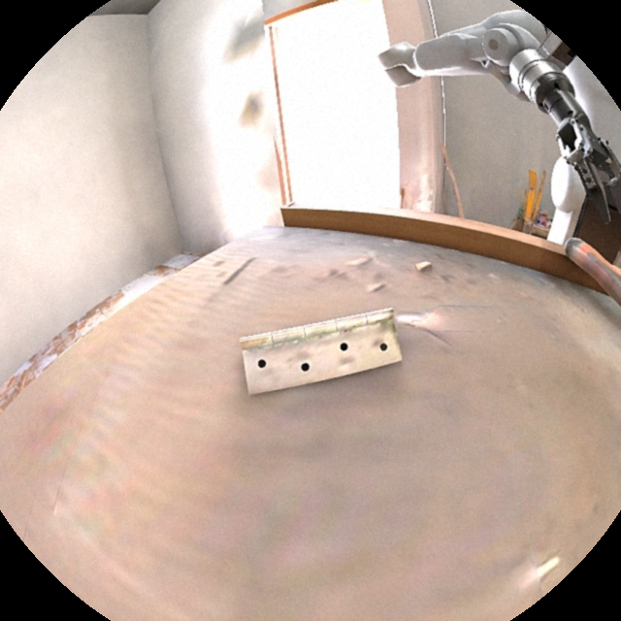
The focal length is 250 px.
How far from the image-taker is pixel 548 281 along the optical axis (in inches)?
8.52

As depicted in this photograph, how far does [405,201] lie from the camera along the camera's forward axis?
128.5 centimetres

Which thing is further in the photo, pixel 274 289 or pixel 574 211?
pixel 574 211

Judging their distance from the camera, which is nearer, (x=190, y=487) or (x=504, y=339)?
(x=190, y=487)

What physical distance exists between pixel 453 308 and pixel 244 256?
0.857ft

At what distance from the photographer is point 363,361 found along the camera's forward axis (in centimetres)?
15.4

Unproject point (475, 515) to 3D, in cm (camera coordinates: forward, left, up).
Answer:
(7.1, -7.5, -9.3)

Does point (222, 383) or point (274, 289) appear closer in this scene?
point (222, 383)

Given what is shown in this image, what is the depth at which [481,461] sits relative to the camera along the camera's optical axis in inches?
3.64

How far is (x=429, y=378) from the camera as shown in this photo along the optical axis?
0.142m

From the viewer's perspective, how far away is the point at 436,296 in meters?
0.213

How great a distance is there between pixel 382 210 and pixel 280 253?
0.160 meters

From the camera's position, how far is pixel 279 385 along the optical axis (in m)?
0.147

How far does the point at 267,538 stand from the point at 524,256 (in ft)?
1.240

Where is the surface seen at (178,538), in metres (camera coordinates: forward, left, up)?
(0.074, 0.062, -0.107)

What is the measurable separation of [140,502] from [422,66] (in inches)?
27.15

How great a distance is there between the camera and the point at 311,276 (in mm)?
264
